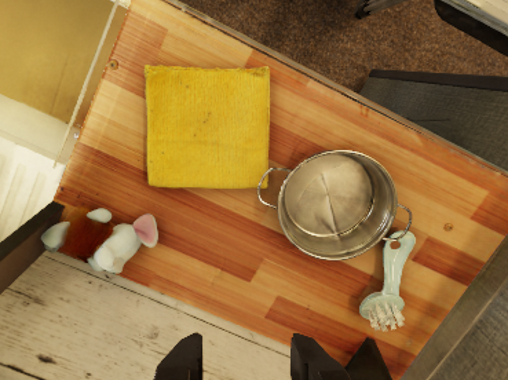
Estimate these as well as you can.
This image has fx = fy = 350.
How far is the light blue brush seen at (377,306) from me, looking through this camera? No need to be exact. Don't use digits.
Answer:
Thirty-two centimetres
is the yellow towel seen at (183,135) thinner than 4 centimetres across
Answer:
No
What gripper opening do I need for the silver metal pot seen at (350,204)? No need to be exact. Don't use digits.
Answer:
Ten centimetres
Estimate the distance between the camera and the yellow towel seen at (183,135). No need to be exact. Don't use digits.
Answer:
Twenty-nine centimetres
